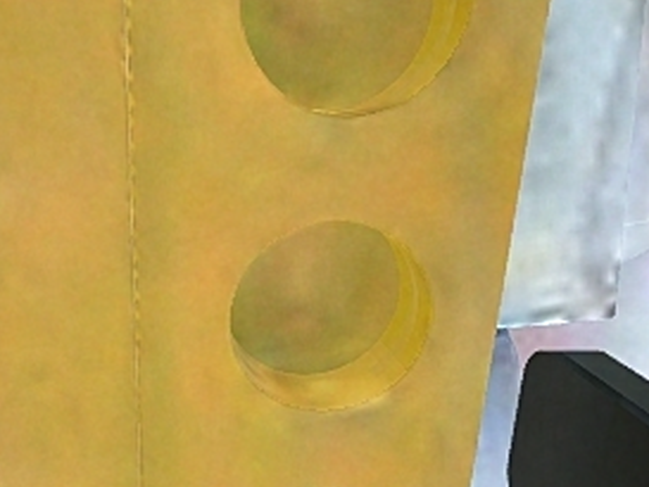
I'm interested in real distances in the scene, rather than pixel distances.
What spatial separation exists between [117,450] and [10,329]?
0.060ft

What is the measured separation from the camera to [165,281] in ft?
0.23

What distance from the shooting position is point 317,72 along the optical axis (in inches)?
3.11

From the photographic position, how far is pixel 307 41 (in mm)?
78

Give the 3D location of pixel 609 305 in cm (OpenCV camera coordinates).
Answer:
(4.3, 1.0, 12.1)

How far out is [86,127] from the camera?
65mm

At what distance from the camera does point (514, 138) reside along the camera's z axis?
0.07 metres

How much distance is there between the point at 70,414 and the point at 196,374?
1.5cm

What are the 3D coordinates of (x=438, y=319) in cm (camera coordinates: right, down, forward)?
(1.1, 0.8, 7.8)

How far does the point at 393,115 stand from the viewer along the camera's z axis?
0.07 m

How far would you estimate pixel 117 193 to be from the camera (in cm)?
6.7

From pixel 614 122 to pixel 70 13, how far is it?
3.29 inches

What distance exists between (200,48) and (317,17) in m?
0.02

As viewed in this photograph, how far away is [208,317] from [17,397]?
0.02 metres

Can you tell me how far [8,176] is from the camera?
6.4cm

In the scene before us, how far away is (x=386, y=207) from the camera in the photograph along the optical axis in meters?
0.07

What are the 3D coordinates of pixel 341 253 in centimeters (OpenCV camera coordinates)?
(0.1, 0.1, 8.5)
